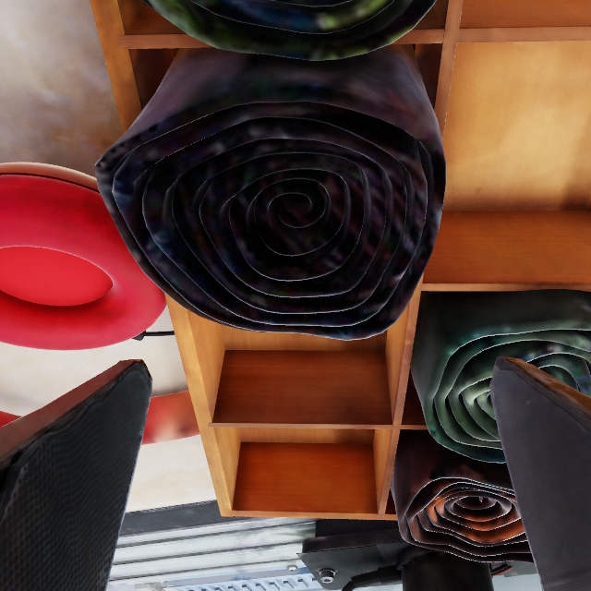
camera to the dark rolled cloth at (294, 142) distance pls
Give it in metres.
The depth is 0.140 metres.
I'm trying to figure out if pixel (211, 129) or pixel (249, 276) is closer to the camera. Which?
Pixel (211, 129), I think.
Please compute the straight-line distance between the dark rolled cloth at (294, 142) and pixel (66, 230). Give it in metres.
About 0.081 metres.
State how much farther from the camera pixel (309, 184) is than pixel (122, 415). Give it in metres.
0.023 metres.
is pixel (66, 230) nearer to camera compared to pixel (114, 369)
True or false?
false
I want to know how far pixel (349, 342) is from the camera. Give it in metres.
Looks like 0.284 metres.
